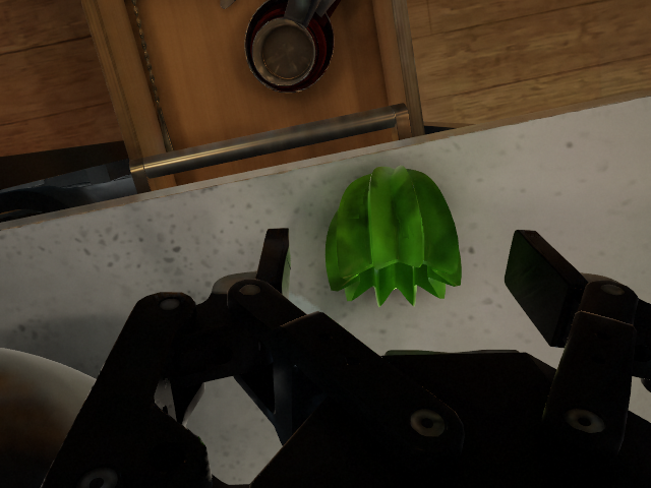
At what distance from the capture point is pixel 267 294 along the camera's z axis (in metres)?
0.117

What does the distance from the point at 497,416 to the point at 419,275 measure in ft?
0.414

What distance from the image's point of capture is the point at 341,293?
242mm

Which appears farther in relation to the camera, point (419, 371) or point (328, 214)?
point (328, 214)

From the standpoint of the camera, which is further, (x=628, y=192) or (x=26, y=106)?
(x=26, y=106)

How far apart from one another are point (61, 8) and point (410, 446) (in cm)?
121.0

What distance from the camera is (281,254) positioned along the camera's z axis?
14.0 centimetres

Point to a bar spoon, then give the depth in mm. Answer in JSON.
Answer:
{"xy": [166, 137], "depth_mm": 507}

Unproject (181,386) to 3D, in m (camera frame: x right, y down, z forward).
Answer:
(-0.035, 0.034, 0.116)

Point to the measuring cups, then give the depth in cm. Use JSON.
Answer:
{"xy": [285, 53], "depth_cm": 47.3}

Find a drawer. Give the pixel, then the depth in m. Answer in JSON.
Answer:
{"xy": [379, 120], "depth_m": 0.290}

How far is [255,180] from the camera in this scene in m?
0.224

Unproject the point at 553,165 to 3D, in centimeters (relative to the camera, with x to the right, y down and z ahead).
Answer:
(11.0, -3.8, 23.3)

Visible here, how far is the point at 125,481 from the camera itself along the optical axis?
0.230 feet

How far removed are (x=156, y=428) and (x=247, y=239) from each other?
0.155 m

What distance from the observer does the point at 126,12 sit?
1.557 ft

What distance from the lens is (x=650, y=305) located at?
127 millimetres

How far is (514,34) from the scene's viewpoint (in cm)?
109.0

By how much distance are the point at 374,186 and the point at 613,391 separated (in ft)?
0.387
